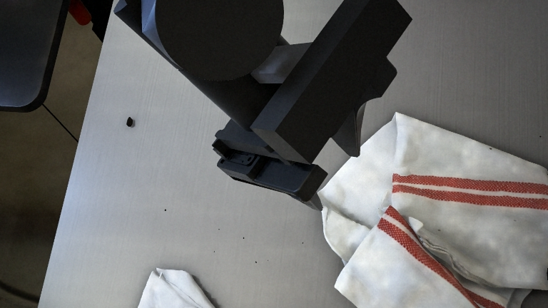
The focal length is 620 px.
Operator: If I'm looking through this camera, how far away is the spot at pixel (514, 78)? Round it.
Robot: Approximately 25 in.
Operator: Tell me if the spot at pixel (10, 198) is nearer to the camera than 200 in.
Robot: Yes.
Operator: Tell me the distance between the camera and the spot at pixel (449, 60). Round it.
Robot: The spot at pixel (449, 60) sits about 25 in away.
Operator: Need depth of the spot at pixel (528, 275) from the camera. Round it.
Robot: It's 21 in away.
